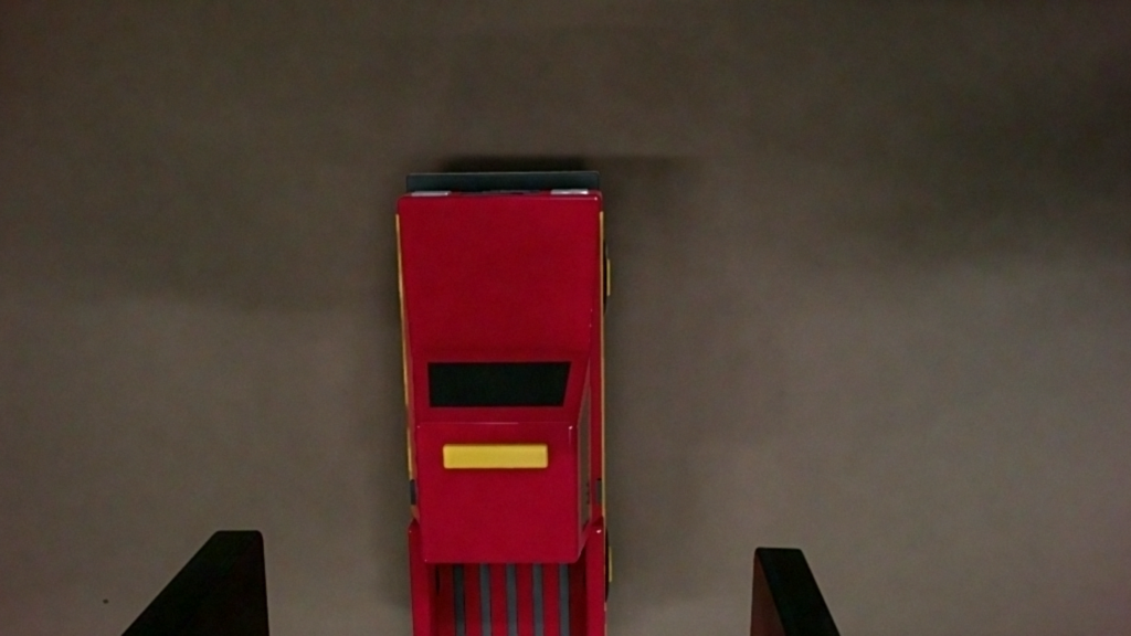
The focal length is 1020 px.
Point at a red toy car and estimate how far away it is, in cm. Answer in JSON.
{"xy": [471, 303], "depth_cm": 22.0}
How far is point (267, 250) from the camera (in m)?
0.245
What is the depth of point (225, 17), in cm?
23.4
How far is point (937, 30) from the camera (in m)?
0.230
